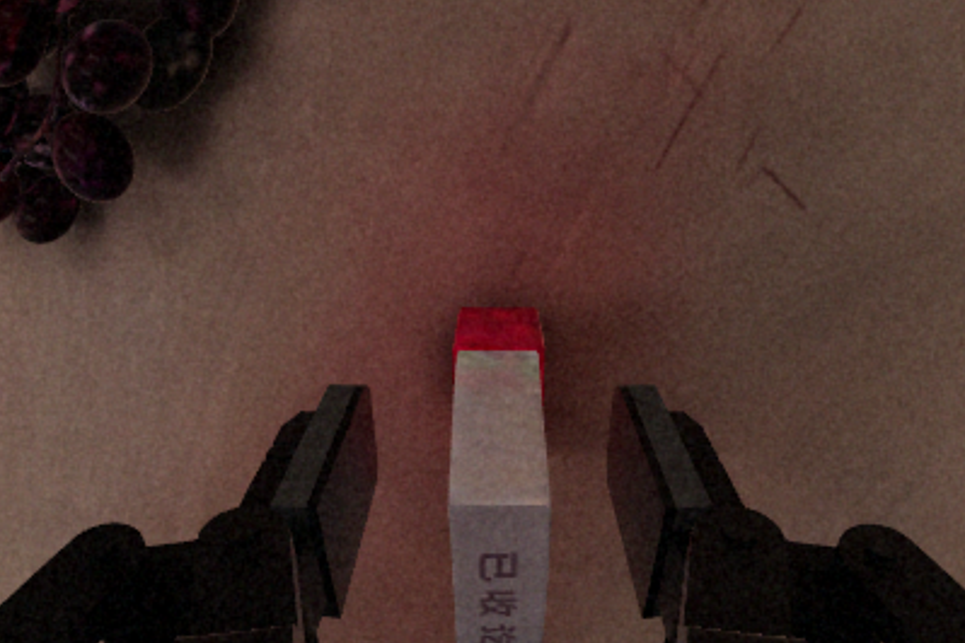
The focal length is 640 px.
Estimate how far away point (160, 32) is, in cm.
10.0
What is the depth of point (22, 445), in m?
0.156
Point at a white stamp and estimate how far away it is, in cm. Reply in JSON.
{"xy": [499, 339], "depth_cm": 12.2}
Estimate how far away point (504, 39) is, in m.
0.117
